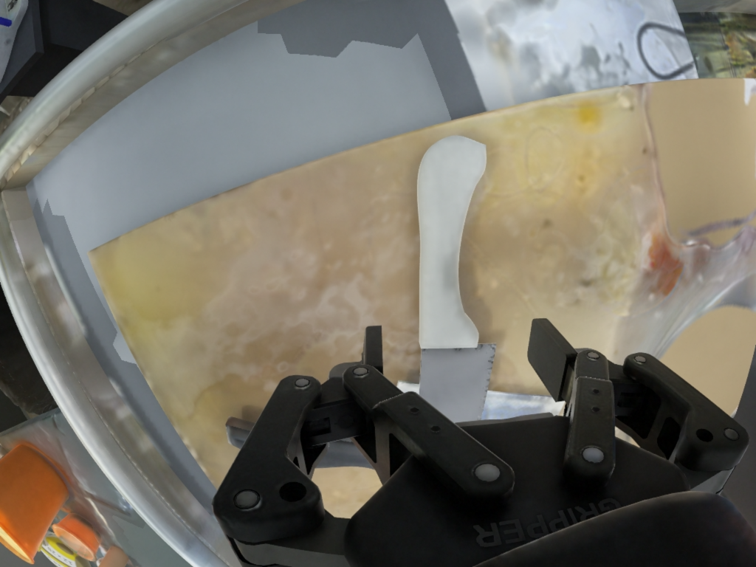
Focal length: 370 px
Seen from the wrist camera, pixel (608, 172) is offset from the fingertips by 4.9 in right.
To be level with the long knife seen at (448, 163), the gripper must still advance 2.1 in.
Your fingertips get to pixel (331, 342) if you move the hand 2.6 in left, 1.6 in down and 2.9 in forward.
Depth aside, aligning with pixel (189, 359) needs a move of 6.9 in left and 2.2 in down.
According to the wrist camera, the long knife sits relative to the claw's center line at 3.0 in up.
